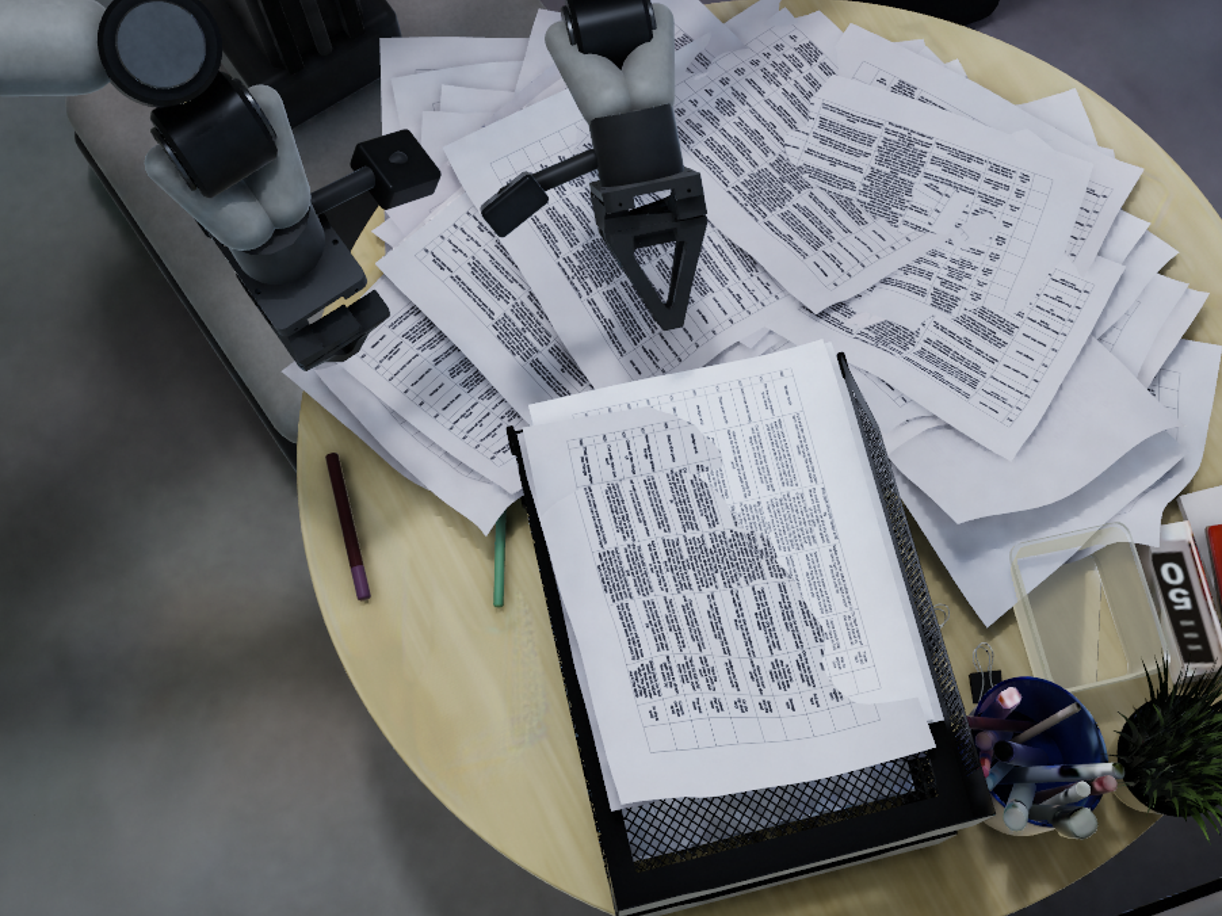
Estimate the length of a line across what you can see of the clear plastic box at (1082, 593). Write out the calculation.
Real span ~ 11.5 cm
Endpoints: (1067, 532), (1105, 685)
Apparent span = sqrt((1105 - 1067)**2 + (685 - 532)**2) = 158 px
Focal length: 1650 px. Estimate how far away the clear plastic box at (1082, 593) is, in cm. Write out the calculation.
Depth = focal length * real span / apparent span = 1650 * 11.5 / 158 = 120.1 cm
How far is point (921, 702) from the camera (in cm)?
109.7
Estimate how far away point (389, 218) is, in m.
1.347
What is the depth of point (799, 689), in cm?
109.9
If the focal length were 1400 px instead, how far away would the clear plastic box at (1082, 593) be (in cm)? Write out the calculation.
Depth = focal length * real span / apparent span = 1400 * 11.5 / 158 = 101.9 cm
